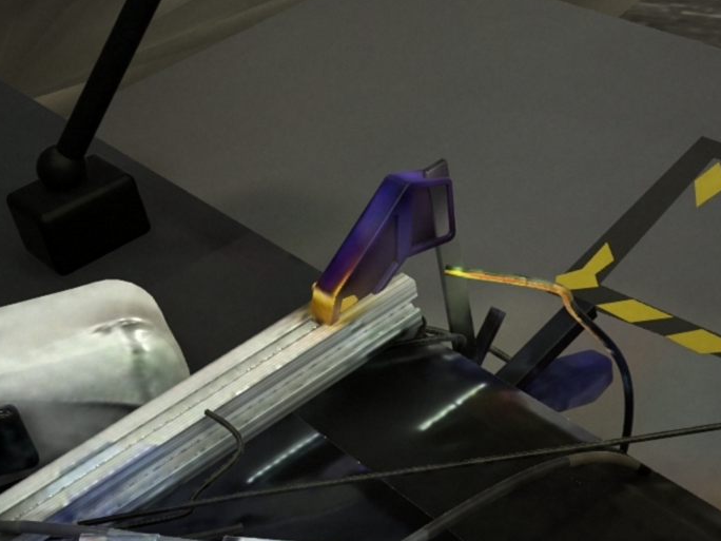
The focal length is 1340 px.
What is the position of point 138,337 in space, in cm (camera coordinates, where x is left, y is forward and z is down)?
(9.5, 59.0, 2.9)

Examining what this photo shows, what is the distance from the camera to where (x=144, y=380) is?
59.2 centimetres

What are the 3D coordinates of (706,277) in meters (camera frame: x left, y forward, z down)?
(-0.543, 2.065, 0.012)

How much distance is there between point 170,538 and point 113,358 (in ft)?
0.386

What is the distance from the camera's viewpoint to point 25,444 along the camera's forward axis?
581mm

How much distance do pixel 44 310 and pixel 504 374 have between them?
227 millimetres

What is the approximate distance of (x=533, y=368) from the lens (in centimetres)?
68.2

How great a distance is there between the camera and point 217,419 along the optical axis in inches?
21.25

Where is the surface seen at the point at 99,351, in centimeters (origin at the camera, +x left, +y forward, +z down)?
(11.1, 58.6, 3.5)

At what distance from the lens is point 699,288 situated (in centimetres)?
204.7

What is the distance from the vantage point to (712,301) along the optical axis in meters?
2.013

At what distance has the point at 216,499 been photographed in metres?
0.505

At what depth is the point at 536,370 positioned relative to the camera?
0.684m

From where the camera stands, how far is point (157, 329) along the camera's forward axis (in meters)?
0.599
